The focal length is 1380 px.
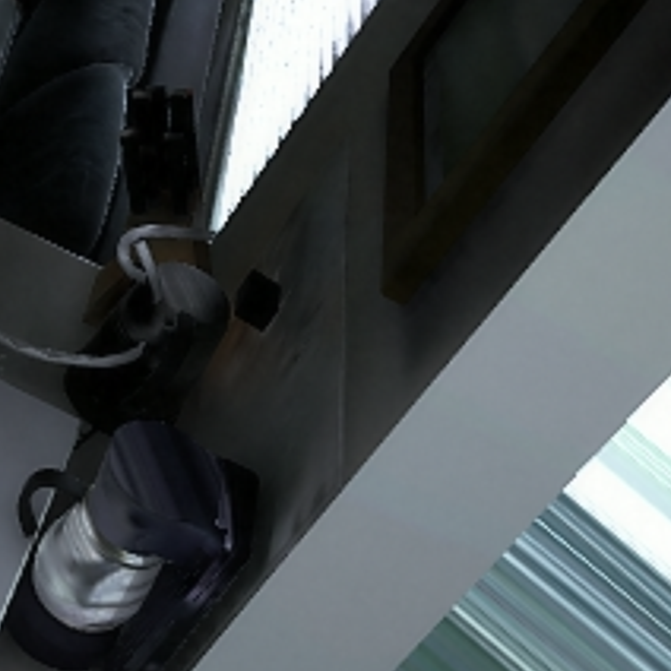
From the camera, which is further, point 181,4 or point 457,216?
point 181,4

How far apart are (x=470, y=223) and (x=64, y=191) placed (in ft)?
3.724

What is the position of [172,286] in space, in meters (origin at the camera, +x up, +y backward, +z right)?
(0.059, -1.641, -0.191)

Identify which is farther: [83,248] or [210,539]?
[83,248]

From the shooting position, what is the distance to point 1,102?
283.3 cm

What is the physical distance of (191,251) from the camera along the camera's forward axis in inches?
69.16

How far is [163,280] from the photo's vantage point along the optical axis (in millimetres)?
1642

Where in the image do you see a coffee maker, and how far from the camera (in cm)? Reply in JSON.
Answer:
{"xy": [166, 479], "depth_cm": 133.8}

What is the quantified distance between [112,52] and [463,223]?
1.654 meters

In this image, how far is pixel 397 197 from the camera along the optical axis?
1.393 meters

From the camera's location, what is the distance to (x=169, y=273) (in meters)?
1.657

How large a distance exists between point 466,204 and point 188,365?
53.5 cm

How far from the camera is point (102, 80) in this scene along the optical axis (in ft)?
8.238

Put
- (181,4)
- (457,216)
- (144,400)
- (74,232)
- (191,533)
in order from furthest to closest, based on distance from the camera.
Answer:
(181,4), (74,232), (144,400), (191,533), (457,216)

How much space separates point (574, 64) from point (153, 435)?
0.546 m

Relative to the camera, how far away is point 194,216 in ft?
5.792

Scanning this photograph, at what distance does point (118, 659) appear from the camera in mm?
1420

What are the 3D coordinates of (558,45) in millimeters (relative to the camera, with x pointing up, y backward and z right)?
(251, -1172, 193)
